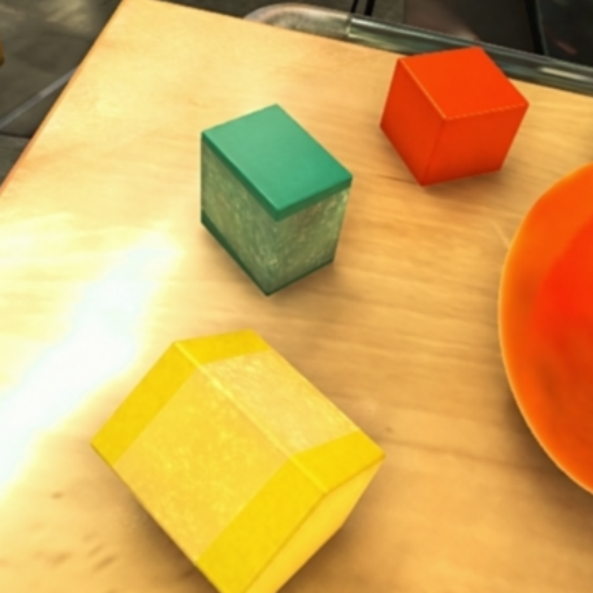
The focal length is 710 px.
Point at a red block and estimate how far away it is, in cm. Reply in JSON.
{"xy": [440, 119], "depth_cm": 20.9}
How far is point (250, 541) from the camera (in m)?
0.118
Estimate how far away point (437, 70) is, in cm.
22.2
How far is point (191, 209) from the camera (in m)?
0.205
